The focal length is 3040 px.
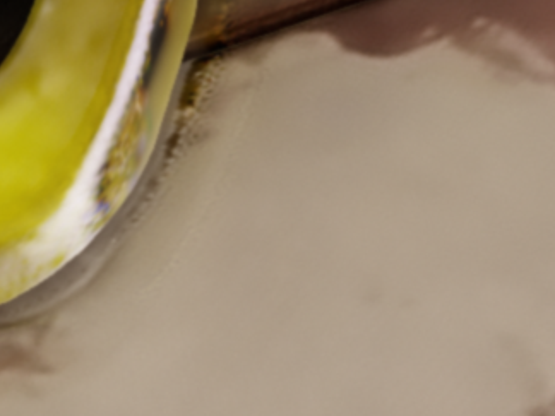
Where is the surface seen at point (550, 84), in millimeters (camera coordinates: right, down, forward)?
(47, -21, 529)

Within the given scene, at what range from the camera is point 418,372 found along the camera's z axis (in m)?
0.502

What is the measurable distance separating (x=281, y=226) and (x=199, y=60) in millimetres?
38

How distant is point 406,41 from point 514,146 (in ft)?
0.095

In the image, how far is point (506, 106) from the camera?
52.7cm

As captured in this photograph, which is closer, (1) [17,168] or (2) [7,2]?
(1) [17,168]

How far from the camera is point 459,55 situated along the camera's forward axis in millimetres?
534

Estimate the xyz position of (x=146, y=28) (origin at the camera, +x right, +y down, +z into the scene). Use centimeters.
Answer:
(-2.2, -3.0, 51.1)

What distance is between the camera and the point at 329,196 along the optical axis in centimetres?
52.1

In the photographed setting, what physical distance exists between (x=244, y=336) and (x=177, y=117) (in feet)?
0.151

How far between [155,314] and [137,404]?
0.057 ft

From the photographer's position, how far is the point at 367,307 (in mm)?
509

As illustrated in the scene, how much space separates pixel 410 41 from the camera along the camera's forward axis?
53.6 cm

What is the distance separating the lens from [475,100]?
52.9 cm

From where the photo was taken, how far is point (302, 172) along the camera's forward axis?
524 millimetres

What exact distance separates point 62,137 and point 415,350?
68 millimetres

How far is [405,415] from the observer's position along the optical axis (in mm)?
498

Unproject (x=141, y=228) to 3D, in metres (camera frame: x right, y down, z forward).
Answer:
(-0.023, 0.004, 0.521)

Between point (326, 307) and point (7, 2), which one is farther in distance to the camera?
point (7, 2)

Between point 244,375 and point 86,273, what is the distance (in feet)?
0.112
